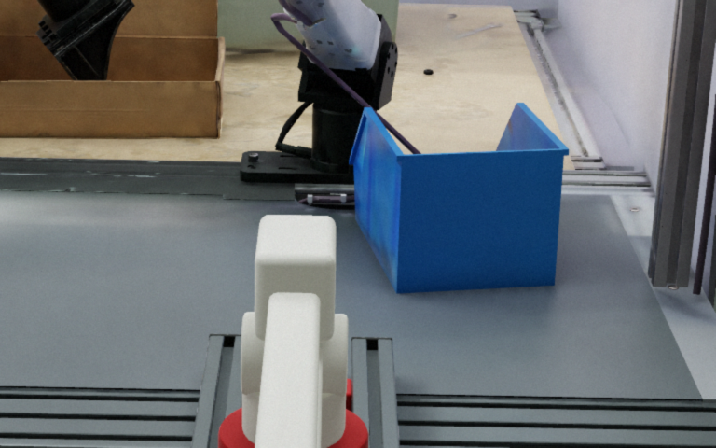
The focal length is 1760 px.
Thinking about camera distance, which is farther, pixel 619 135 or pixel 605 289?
pixel 619 135

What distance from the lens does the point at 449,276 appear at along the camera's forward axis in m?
1.450

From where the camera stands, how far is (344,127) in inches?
66.03

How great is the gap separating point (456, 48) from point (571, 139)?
348mm

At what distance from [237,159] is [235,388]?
1.990 feet

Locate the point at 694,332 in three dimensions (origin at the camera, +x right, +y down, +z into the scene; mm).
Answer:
(265, 86, 1388)

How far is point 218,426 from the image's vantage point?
45.97 inches

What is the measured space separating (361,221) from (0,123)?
45.5cm

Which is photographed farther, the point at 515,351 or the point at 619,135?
the point at 619,135

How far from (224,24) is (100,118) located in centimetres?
34.7

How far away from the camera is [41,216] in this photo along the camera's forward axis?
159.6 centimetres

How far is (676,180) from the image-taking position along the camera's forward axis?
1.442 m

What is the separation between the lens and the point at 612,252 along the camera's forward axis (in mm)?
1547

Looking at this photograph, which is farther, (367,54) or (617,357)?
(367,54)

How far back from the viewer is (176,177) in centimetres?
170.3

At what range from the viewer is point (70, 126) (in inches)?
71.86

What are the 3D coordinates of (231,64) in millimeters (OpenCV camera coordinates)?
(-152, -191, 2115)
